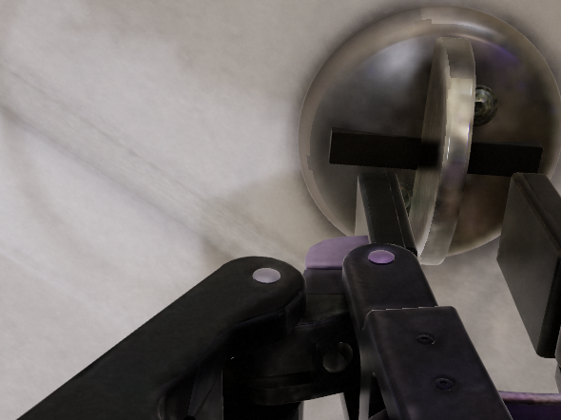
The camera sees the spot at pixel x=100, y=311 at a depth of 22 cm.
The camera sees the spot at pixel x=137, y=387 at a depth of 10 cm.
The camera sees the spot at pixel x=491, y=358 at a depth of 22 cm.
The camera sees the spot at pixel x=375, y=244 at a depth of 13 cm.
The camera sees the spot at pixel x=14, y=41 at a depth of 19 cm.
